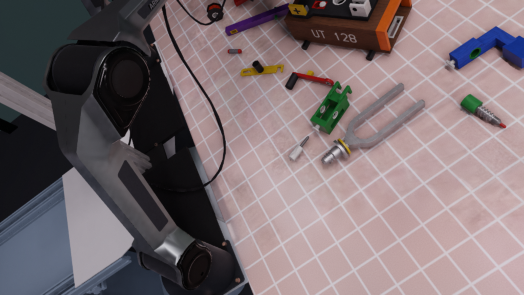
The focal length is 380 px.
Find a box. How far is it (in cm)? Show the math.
Pixel: (355, 35)
Opposite edges: (294, 39), (402, 27)
Span in pixels = √((402 - 294)² + (39 - 27)²) = 109 px
True span ≈ 20.9 cm
Distance from the camera = focal length · true span / span in pixels = 380 · 20.9 / 109 = 72.9 cm
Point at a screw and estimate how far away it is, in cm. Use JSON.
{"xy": [470, 105], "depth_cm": 56.1}
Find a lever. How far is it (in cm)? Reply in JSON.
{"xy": [291, 83], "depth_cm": 73.3}
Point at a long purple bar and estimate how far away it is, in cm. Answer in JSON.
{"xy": [250, 20], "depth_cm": 85.4}
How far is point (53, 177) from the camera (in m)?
2.208
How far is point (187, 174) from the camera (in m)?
0.765
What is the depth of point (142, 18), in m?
0.406
